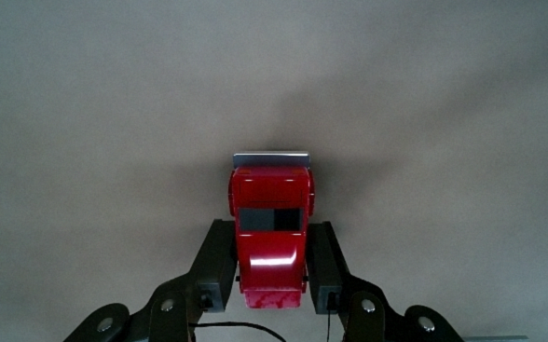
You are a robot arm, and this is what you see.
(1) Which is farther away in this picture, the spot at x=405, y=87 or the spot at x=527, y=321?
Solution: The spot at x=527, y=321
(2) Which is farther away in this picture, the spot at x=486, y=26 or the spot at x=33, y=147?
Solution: The spot at x=33, y=147
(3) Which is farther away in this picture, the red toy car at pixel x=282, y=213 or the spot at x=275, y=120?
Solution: The spot at x=275, y=120
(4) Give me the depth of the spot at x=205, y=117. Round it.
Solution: 13 cm
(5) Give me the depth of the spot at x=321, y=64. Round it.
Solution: 11 cm
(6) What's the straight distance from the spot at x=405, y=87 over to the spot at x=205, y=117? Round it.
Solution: 12 cm
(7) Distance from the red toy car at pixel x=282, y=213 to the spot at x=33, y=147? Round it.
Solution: 17 cm
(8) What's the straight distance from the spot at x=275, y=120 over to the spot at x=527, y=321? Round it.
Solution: 33 cm
